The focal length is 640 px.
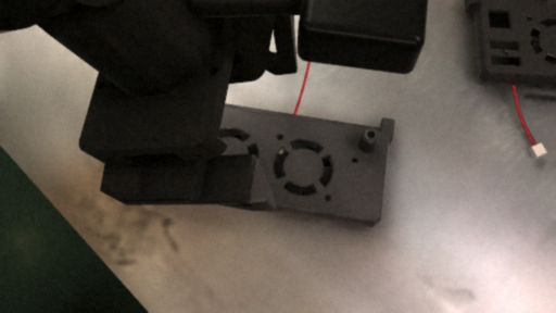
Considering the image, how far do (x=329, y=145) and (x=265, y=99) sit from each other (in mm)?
54

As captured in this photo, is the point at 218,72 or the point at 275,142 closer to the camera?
the point at 218,72

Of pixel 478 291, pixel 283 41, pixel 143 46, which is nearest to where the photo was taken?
pixel 143 46

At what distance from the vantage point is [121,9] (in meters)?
0.213

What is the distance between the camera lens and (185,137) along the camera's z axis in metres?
0.238

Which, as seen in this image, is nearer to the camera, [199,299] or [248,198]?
[248,198]

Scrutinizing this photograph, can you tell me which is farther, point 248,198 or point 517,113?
point 517,113

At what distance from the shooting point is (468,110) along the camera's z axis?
0.396 meters

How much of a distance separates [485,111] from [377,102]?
2.66 inches

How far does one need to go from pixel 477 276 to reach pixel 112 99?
22.2 centimetres

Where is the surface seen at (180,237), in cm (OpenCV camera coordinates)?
(-5.5, 4.6, 36.0)

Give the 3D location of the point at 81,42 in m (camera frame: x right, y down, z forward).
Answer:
(-0.068, -0.039, 0.222)

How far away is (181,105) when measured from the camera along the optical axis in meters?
0.245

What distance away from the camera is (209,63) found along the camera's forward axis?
0.811 ft

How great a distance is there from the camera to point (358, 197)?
1.169 feet

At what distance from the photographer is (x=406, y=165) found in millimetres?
381

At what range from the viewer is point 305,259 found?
358 millimetres

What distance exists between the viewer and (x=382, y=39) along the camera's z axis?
0.680 ft

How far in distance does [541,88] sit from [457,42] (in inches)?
2.34

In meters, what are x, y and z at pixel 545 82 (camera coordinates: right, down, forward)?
(0.165, -0.046, 0.395)

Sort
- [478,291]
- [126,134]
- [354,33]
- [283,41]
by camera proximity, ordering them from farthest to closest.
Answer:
1. [478,291]
2. [283,41]
3. [126,134]
4. [354,33]

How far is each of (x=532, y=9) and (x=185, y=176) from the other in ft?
0.881

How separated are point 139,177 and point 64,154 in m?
0.128
